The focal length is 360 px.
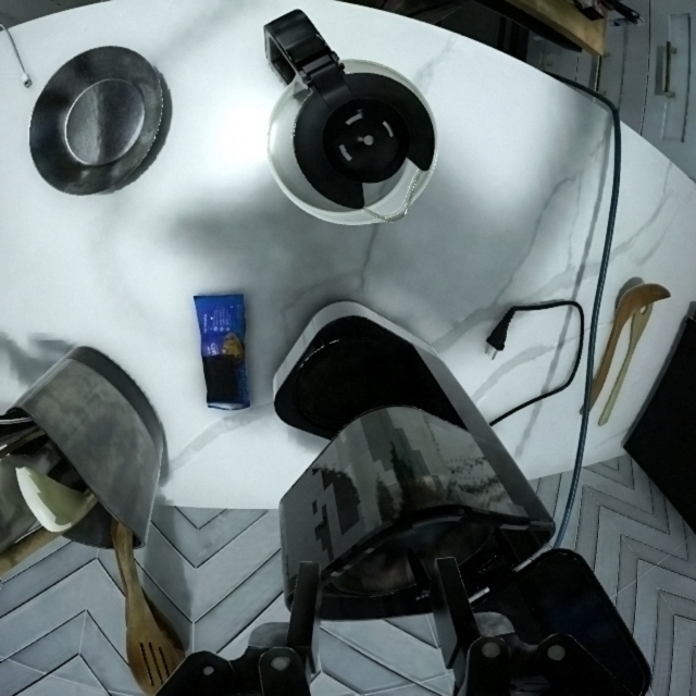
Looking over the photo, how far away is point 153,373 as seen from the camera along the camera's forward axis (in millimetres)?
356

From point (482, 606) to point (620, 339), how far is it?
1.602 feet

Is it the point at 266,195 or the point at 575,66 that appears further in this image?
the point at 575,66

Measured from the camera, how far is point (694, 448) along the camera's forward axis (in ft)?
1.498

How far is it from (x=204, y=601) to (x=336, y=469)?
1.124 ft

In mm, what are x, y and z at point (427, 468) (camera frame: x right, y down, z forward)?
(39, 59, 167)

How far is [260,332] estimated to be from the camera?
0.359 meters

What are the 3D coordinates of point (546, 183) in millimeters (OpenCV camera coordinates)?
(223, -185, 332)

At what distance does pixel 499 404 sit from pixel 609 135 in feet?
1.325

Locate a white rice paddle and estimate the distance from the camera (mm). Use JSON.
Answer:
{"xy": [60, 500], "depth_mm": 190}

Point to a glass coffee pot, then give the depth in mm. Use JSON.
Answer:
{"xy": [364, 159], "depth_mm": 204}

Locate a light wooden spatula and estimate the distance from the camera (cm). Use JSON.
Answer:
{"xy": [635, 325], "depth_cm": 46.8}

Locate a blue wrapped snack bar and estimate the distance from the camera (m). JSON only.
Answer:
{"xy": [221, 337], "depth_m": 0.341}

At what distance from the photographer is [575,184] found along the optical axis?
0.337 m

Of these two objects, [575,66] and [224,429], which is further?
[575,66]

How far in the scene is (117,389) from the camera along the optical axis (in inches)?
12.26

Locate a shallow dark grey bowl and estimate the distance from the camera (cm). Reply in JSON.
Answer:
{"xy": [74, 126], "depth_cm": 21.4}

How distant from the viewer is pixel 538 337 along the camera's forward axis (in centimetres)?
43.9

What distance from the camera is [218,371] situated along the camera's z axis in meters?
0.358

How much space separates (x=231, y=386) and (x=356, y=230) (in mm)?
207

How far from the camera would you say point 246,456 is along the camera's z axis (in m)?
0.440

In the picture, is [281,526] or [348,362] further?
[348,362]
